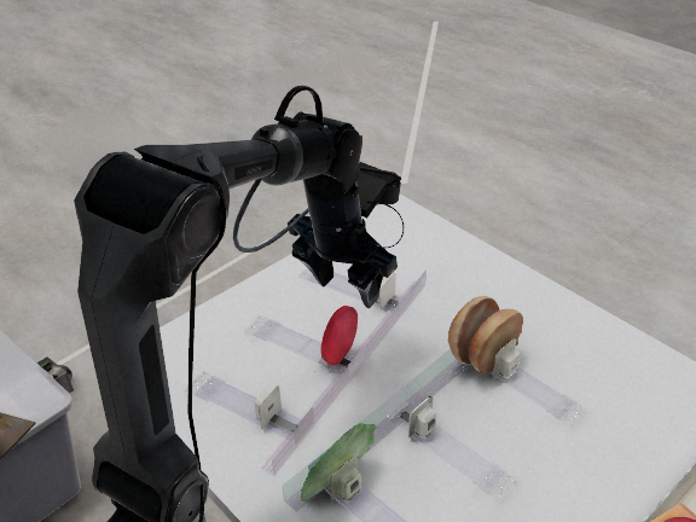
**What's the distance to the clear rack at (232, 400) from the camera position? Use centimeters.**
Approx. 100.6 cm

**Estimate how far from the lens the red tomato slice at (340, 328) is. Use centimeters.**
Approx. 101.8 cm

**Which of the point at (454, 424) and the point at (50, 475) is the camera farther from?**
The point at (50, 475)

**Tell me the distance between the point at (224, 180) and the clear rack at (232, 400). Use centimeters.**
Approx. 46.7 cm

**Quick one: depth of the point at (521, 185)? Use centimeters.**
Approx. 271.8 cm

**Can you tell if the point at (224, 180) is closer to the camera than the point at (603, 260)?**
Yes

